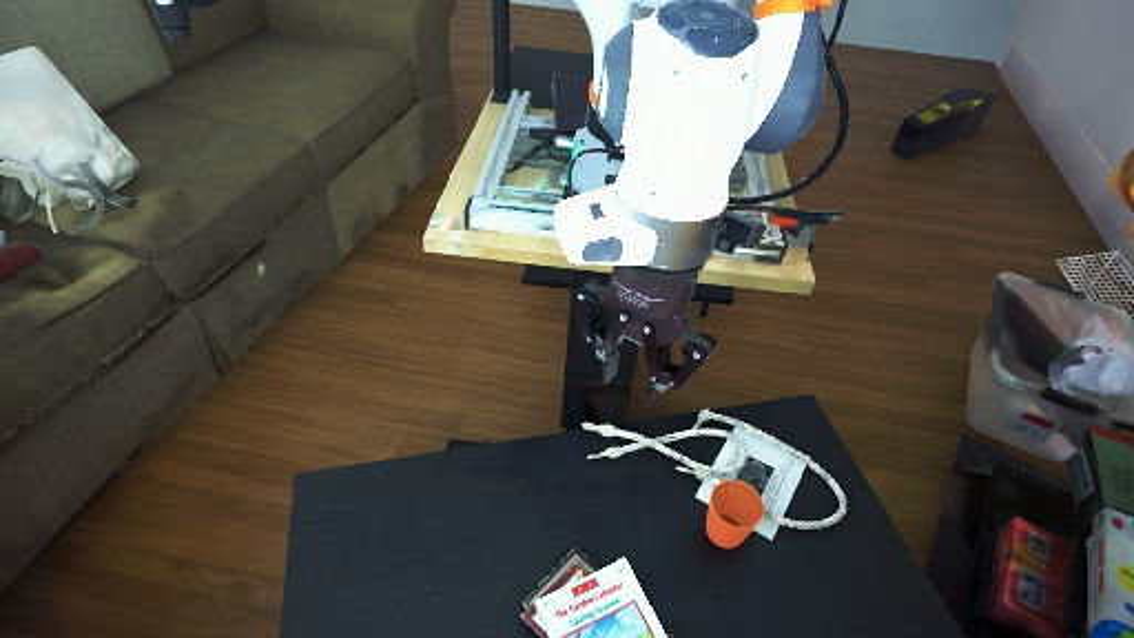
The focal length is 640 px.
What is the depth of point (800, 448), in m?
1.076
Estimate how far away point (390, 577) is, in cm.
88.5
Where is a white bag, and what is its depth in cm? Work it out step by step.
Pixel: (34, 100)
Opposite edges: (27, 168), (92, 110)
Span in pixels = sqrt((92 - 27)^2 + (168 - 110)^2) = 87 px
Actual span: about 18.2 cm
Distance from the camera = focal length * actual span / span in pixels = 640 * 18.2 / 87 = 133.9 cm
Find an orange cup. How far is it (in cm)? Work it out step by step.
Pixel: (734, 506)
Opposite edges: (735, 481), (735, 547)
Span in pixels = 547 - 481 = 66 px
Actual span: about 9.2 cm
Distance from the camera = focal length * actual span / span in pixels = 640 * 9.2 / 66 = 89.2 cm
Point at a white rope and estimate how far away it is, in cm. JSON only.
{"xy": [692, 464], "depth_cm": 102.3}
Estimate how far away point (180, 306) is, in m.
1.436
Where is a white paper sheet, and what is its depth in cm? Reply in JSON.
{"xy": [778, 470], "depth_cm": 103.9}
